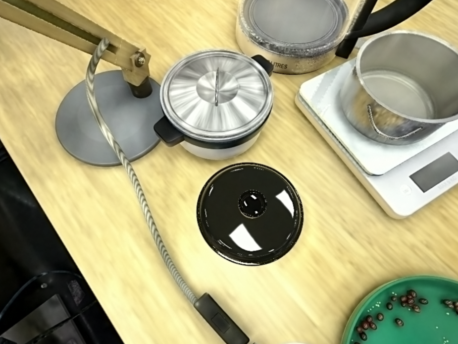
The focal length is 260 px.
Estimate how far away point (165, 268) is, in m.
0.279
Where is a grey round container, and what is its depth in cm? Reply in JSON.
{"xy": [209, 150], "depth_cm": 29.4}
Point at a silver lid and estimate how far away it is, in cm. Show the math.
Position in the image: (207, 86)
Edges: (163, 93), (272, 93)
Size in the image = 272 − 163 = 109 px
Physical size ≈ 11.7 cm
Distance from the camera = focal length × physical size / size in the image = 260 × 11.7 / 109 = 27.9 cm
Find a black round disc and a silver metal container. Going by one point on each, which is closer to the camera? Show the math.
Black round disc: pixel (261, 199), depth ≈ 27.7 cm
Silver metal container: pixel (413, 74), depth ≈ 32.3 cm
Depths: 27.7 < 32.3
Closer: black round disc
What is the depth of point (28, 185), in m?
0.315
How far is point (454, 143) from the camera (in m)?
0.313
